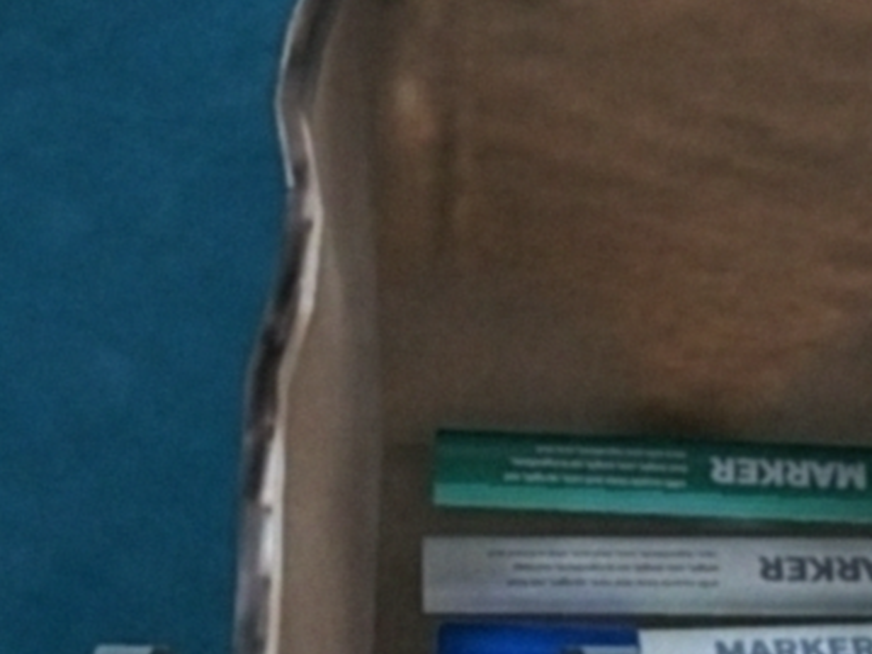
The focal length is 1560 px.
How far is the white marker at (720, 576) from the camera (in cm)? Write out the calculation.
Real size ~ 1.5 cm
Opposite edges: (720, 537), (720, 614)
Size in pixels = 614 - 537 = 77 px
Depth = focal length * real size / size in pixels = 1560 * 1.5 / 77 = 30.4 cm
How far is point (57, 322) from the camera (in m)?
0.343
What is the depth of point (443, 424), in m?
0.316
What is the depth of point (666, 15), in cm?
20.7
